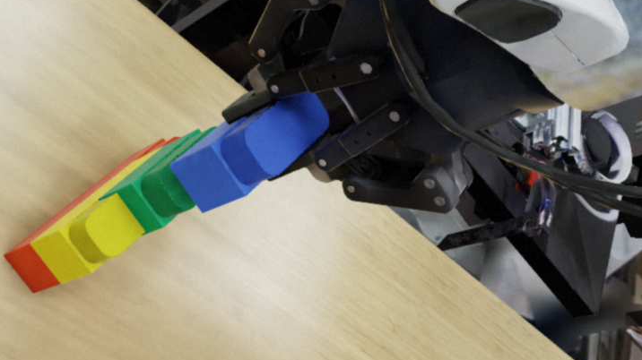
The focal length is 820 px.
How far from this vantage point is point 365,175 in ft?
1.33

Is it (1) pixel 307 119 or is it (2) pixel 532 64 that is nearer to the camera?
(2) pixel 532 64

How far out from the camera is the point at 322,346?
67.7cm

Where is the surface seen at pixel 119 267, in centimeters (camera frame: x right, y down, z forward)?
(-13.9, 6.0, 56.6)

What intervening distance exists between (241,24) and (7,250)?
2.542 ft

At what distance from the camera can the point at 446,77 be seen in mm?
312

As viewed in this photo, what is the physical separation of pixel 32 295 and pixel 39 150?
0.318ft

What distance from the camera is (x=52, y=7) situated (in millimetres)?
581

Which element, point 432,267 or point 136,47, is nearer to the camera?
point 136,47

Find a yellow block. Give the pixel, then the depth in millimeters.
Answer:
(94, 235), 451 millimeters

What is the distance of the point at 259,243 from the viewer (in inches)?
25.93

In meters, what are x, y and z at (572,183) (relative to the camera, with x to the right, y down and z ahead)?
(0.114, 0.001, 0.373)

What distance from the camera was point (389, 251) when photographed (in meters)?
0.77

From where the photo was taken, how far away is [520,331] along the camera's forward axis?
2.880 ft

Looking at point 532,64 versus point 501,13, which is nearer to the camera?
point 501,13

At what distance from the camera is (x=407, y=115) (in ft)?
1.18

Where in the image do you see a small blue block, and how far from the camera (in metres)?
[209, 167], 0.408 metres

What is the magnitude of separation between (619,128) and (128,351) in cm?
69.6

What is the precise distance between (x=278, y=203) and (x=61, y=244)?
245 millimetres
